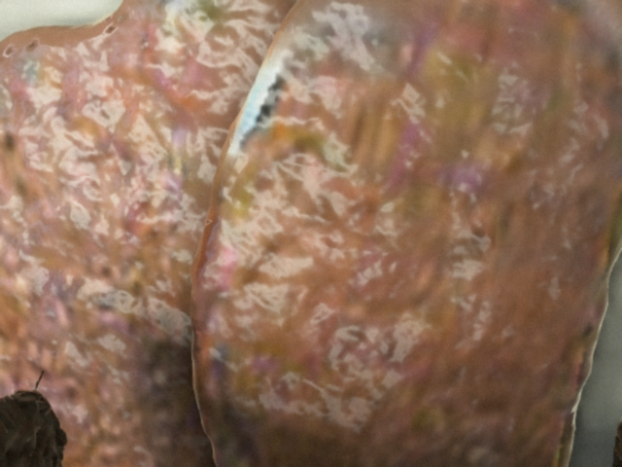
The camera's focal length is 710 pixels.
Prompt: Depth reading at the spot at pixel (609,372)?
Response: Measured from the camera, the spot at pixel (609,372) is 119 millimetres away.

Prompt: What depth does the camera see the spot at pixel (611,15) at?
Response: In camera coordinates, the spot at pixel (611,15) has a depth of 94 millimetres.

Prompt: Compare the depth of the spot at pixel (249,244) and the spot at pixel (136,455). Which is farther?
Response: In this photo, of the spot at pixel (249,244) and the spot at pixel (136,455), the more distant one is the spot at pixel (136,455).

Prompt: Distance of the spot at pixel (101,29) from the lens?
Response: The distance between the camera and the spot at pixel (101,29) comes out to 109 millimetres.

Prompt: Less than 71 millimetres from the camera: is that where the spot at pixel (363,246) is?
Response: no

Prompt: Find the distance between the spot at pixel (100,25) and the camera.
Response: Along the camera's viewing axis, the spot at pixel (100,25) is 110 millimetres out.

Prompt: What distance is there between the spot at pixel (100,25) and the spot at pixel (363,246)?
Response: The 3D distance between the spot at pixel (100,25) and the spot at pixel (363,246) comes to 53 millimetres.

